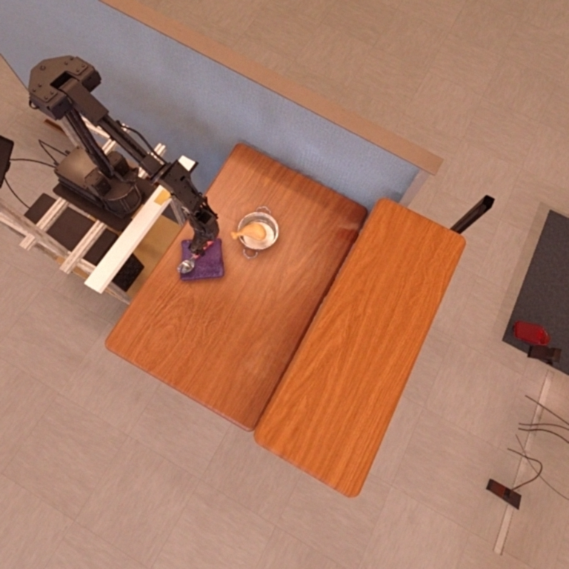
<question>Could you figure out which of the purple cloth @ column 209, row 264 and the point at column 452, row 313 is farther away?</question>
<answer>the point at column 452, row 313</answer>
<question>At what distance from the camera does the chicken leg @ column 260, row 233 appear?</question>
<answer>0.93m</answer>
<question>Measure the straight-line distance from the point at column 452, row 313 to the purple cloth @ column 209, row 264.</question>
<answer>1.10m</answer>
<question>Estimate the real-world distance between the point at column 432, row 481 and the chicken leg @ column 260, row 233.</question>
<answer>1.12m</answer>
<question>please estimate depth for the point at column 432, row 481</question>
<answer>1.39m</answer>
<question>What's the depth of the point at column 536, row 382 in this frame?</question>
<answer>1.51m</answer>
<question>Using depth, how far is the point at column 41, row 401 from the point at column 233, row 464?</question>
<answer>0.74m</answer>
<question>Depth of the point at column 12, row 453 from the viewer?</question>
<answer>1.34m</answer>
